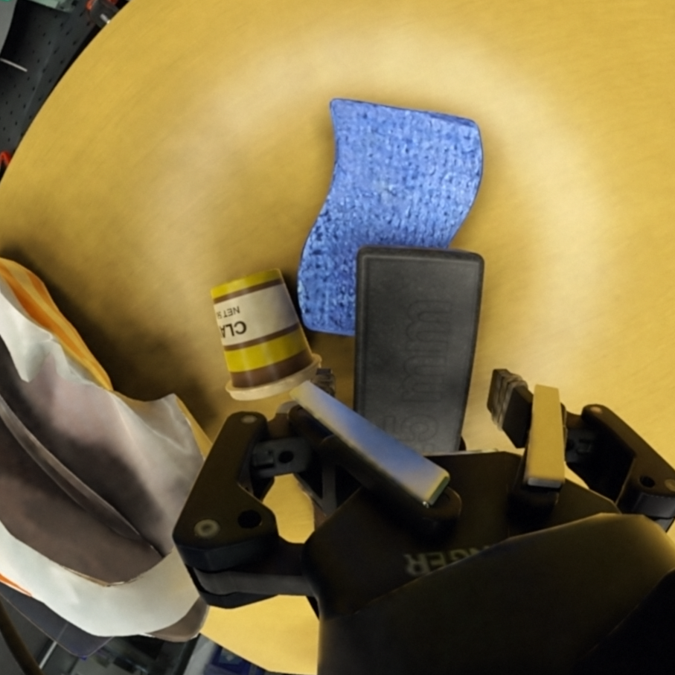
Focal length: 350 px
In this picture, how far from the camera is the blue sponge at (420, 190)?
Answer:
Roughly 13.8 centimeters.
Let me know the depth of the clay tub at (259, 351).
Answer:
Roughly 15.6 centimeters.
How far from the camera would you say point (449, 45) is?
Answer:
Roughly 12.5 centimeters.
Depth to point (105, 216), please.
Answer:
Roughly 18.9 centimeters.
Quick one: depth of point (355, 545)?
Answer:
Roughly 6.4 centimeters.
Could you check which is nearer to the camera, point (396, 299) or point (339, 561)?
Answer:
Point (339, 561).
